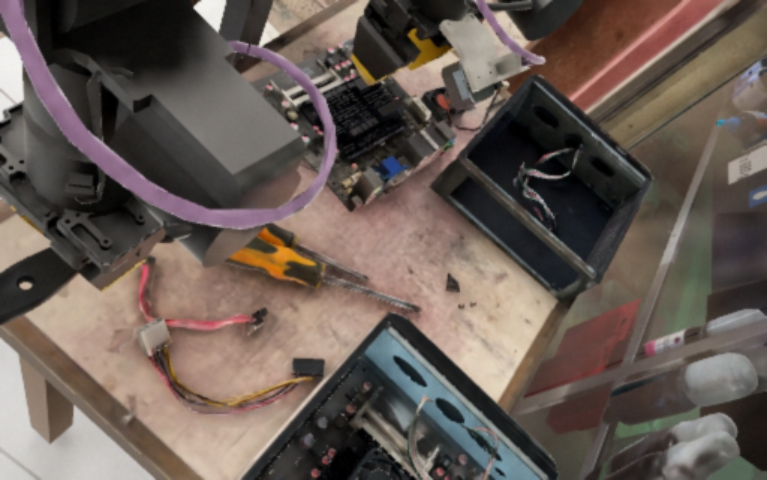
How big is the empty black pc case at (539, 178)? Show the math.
True span ≈ 18.9 cm
Edges: (482, 128), (618, 248)
Span in the image = √((618 - 482)² + (248 - 128)²) = 181 px
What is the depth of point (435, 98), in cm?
73.5
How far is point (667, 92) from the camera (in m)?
1.173
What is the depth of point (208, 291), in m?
0.527
